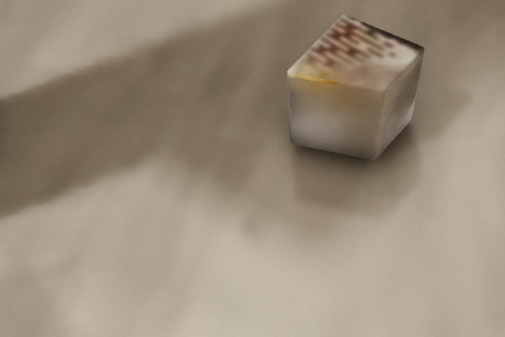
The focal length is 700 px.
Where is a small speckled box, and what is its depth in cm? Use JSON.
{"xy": [352, 95], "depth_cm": 24.2}
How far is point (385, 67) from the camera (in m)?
0.24
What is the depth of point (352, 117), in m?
0.25
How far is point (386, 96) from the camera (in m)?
0.24
